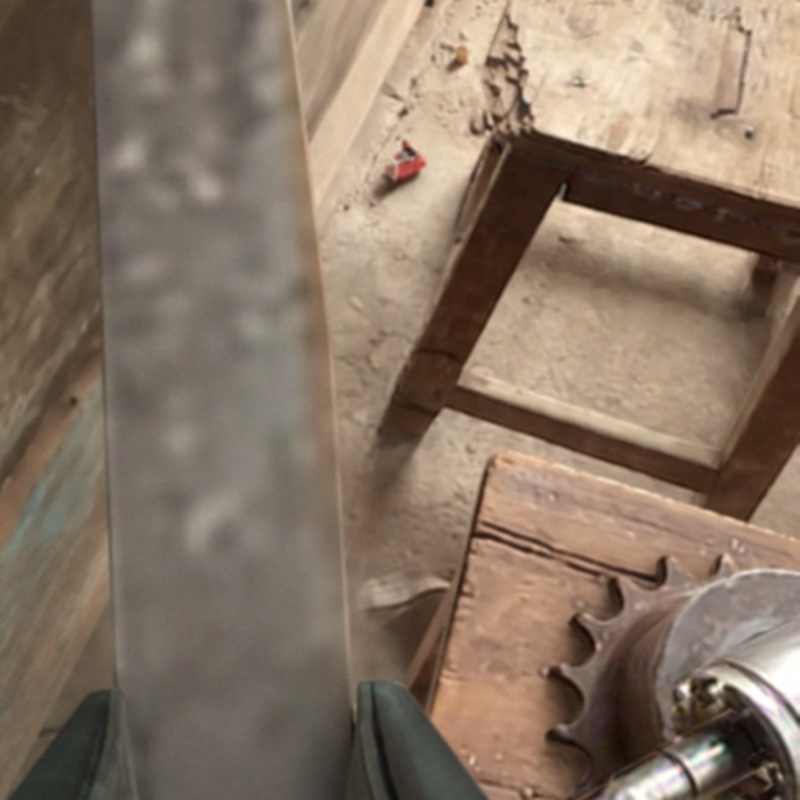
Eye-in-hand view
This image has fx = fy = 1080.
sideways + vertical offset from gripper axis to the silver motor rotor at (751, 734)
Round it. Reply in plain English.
It's 7 inches right and 8 inches down in the gripper's frame.

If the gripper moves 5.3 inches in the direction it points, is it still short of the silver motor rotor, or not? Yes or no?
yes

